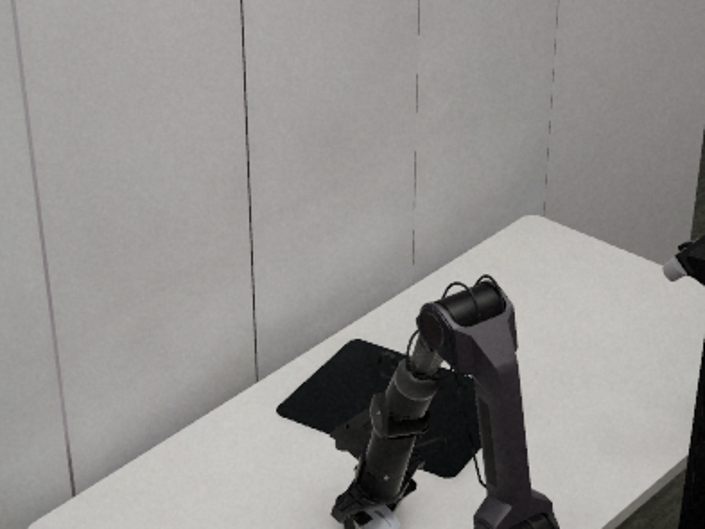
1. Would you say pixel x=20, y=34 is behind pixel x=266, y=178, depth-wise, from the camera's view? (yes/no)
No
2. depth from camera for pixel x=372, y=2
Report lengths in cm. Number only.
254
3. Report the depth value at pixel x=101, y=502. Report lengths in cm. Number only.
232
4. How much distance separates the camera from pixel x=173, y=338 in cm? Number only.
243
5. Estimate depth: pixel x=253, y=196. Report lengths in cm. Number only.
247
6. Can you measure pixel x=20, y=34 to pixel x=266, y=178 in cm? Number only.
58
